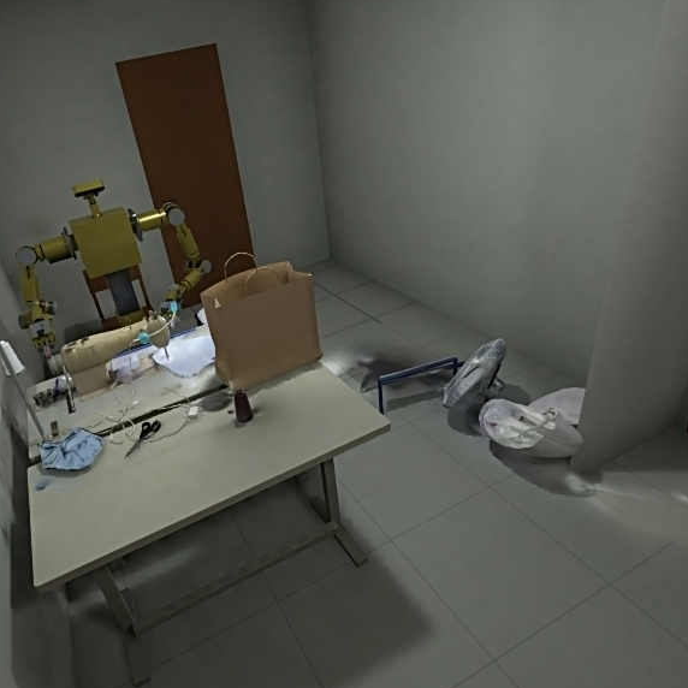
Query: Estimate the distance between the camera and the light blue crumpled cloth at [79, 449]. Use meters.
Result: 1.60
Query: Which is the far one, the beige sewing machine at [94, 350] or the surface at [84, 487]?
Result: beige sewing machine at [94, 350]
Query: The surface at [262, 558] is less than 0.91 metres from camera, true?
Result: nope
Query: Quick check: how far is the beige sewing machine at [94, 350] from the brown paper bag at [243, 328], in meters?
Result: 0.68
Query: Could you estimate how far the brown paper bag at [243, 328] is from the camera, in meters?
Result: 1.81
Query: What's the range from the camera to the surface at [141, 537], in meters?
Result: 1.34
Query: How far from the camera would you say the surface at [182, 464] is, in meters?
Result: 1.58
